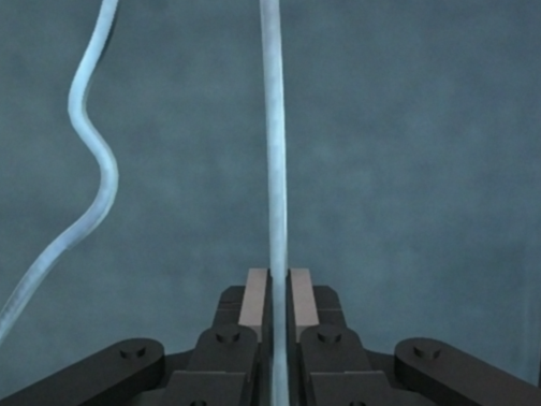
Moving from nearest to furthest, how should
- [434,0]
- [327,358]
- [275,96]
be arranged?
[327,358] < [275,96] < [434,0]

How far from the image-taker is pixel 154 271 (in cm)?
21.9

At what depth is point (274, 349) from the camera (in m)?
0.153

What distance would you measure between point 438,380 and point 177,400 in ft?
0.148

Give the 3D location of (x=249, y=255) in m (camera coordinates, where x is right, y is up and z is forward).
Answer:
(-0.008, -0.020, 0.216)

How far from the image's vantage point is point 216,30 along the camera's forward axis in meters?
0.190

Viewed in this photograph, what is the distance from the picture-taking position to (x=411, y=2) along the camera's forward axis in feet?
0.611

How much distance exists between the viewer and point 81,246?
0.708 ft

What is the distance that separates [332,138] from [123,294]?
103 mm

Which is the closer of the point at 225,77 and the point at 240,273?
the point at 225,77

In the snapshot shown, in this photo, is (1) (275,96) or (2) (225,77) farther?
(2) (225,77)

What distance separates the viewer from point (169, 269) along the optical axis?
8.59 inches

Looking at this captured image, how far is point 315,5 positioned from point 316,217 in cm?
7.6

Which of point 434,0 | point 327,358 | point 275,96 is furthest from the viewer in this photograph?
point 434,0

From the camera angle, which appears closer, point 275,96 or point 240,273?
point 275,96

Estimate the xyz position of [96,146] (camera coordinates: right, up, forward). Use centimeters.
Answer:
(-4.3, 1.4, 13.5)

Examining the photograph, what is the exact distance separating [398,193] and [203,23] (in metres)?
0.093

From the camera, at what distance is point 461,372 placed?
0.330 feet

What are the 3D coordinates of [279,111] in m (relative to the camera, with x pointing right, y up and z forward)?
(0.002, 0.022, 0.134)

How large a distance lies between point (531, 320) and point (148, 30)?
0.600 ft

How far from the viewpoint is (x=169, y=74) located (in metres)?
0.195

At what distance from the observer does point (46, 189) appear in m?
0.209

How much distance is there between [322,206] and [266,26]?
94 mm
